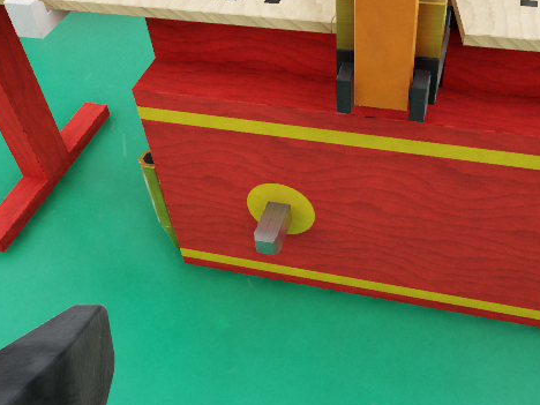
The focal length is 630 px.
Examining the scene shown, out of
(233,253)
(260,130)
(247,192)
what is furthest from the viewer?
(233,253)

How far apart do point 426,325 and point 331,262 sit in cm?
5.1

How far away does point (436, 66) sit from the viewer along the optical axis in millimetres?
179

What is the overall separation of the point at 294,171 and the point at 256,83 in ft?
0.121

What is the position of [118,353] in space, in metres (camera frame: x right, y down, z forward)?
(-0.068, 0.068, 0.285)

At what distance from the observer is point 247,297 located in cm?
30.0

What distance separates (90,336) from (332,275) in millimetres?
223

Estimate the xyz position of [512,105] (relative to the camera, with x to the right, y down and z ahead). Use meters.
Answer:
(0.084, -0.034, 0.217)

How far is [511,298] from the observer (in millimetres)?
263

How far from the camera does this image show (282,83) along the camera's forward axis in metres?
0.239

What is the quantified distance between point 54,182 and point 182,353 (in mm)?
144

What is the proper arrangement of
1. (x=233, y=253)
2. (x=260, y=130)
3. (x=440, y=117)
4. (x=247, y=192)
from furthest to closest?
(x=233, y=253) > (x=247, y=192) > (x=260, y=130) > (x=440, y=117)

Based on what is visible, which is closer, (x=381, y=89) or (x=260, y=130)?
(x=381, y=89)

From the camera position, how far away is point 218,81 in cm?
24.4

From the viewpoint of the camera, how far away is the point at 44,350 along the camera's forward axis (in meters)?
0.065

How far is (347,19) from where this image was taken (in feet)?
0.586

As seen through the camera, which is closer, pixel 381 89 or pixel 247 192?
pixel 381 89

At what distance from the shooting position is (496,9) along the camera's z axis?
7.31 inches

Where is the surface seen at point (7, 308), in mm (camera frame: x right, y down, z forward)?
(-126, 51, 310)

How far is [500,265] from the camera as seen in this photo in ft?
0.825

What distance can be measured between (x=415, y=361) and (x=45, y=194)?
224mm

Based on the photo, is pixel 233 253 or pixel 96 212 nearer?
pixel 233 253
